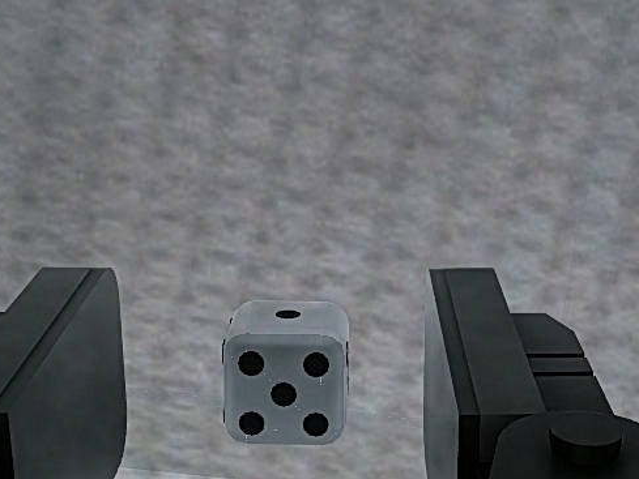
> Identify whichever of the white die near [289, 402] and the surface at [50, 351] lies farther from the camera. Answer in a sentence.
That would be the white die near [289, 402].
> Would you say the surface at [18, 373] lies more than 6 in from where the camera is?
No
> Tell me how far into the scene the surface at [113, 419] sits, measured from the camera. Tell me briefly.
4.9 in from the camera.
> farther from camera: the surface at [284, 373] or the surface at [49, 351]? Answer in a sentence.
The surface at [284, 373] is further away.
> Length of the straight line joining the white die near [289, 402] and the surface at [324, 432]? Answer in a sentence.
I'd say 0.2 in.
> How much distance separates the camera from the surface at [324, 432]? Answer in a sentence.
It's roughly 5.8 in from the lens.
